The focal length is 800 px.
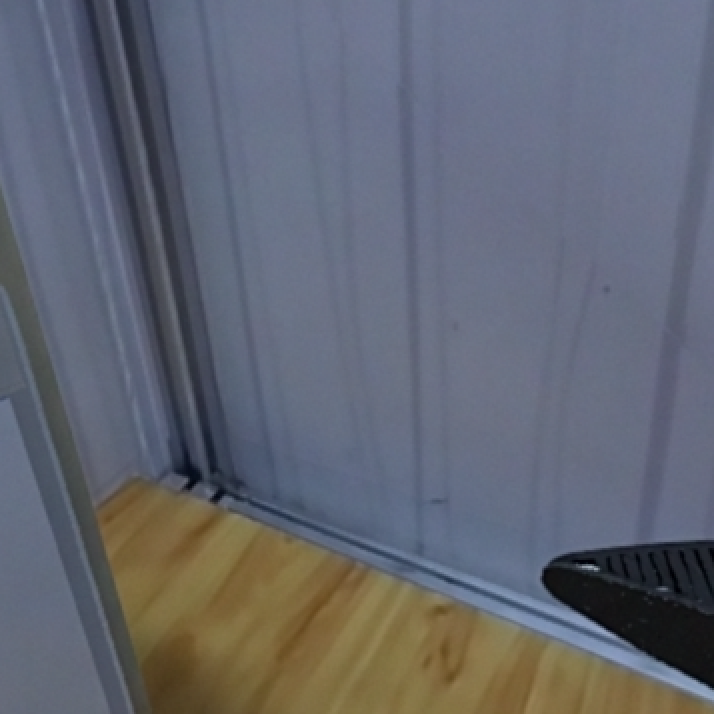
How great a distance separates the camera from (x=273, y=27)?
17.26 inches

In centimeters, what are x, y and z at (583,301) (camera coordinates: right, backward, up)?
(11.5, -44.0, 3.1)

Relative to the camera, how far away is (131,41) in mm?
478

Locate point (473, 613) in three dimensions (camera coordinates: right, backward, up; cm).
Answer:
(6.3, -48.8, -14.7)

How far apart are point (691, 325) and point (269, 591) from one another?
0.28 m

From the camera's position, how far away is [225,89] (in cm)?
47.4

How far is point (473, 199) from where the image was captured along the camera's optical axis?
43.8 cm

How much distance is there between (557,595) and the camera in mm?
198

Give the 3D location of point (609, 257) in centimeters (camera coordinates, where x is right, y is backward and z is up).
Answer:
(12.3, -42.1, 5.2)

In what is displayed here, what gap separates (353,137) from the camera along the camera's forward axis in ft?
1.48

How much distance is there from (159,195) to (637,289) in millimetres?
306

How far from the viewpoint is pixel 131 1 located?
463mm

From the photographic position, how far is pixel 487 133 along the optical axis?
16.36 inches

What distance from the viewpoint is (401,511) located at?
0.59m

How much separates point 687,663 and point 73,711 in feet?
0.43
